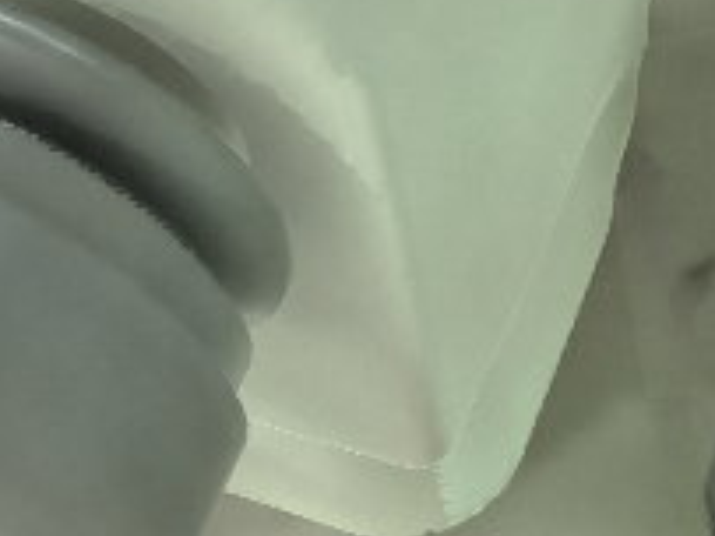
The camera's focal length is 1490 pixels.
Estimate depth: pixel (213, 343). [cm] Roughly is fine. Use a full sentence. Pixel (213, 343) is at a depth of 18 cm.
How much farther than pixel (103, 340) is pixel (371, 202) from the camera (cm)? Roughly is fine. Use a full sentence. Pixel (371, 202) is more remote from the camera than pixel (103, 340) by 4 cm.
Tell me whether pixel (607, 72) is closer to the camera than pixel (632, 414). Yep
Camera-to-pixel (568, 199) range (cm)? Roughly is fine. Use a full sentence. The range from the camera to pixel (568, 199) is 33 cm.
Could you estimate how far pixel (607, 326) is from the camera (cm)? Roughly is fine. Use a full sentence. The range from the camera to pixel (607, 326) is 38 cm.
